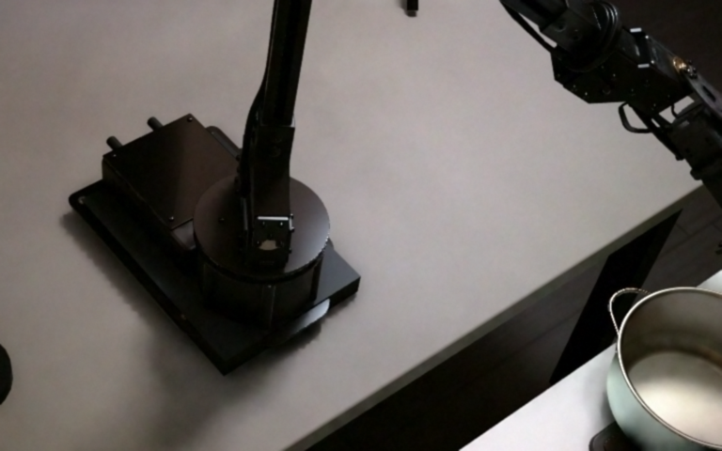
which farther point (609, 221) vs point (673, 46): Point (673, 46).
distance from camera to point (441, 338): 0.918 metres.
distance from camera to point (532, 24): 1.181 metres.
